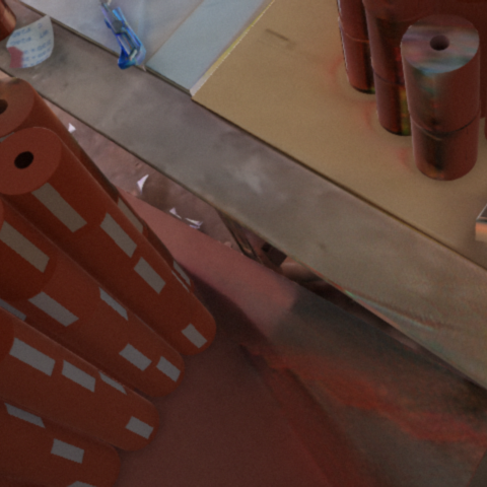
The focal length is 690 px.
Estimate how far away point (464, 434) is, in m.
0.956
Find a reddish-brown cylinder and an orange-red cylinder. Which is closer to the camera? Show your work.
Reddish-brown cylinder: at (435, 55), depth ≈ 68.5 cm
Orange-red cylinder: at (14, 455), depth ≈ 78.6 cm
Compare the depths: 68.5 < 78.6
Closer to the camera: reddish-brown cylinder
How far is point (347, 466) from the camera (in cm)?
96.7
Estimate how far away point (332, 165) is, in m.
0.891
